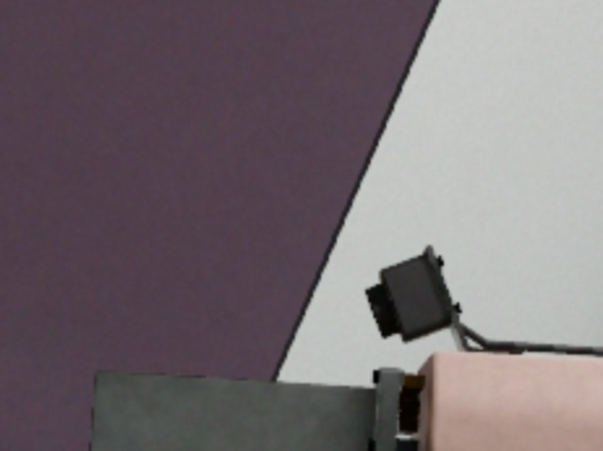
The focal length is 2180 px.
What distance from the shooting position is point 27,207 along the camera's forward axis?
2.339 ft

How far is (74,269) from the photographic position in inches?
29.88

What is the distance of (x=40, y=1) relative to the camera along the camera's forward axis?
668mm

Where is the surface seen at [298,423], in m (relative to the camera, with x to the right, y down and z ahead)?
(-0.001, 0.060, 0.656)

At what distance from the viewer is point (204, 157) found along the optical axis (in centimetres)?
81.0

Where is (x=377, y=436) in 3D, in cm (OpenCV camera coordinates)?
(2.2, 6.2, 63.6)

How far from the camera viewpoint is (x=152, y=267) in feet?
2.661

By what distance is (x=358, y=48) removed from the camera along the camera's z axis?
2.920 feet

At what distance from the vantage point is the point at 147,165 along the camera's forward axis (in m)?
0.773

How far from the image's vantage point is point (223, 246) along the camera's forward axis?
857 mm

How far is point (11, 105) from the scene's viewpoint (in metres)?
0.679
